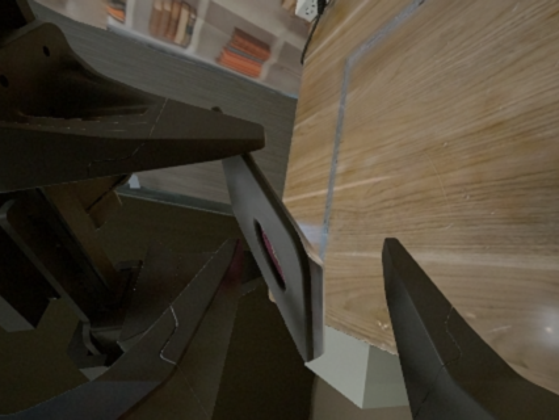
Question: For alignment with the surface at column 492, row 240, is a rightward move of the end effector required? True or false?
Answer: True

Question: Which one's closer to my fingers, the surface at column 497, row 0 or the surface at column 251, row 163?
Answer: surface at column 251, row 163

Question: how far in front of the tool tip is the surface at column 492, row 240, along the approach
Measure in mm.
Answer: 132

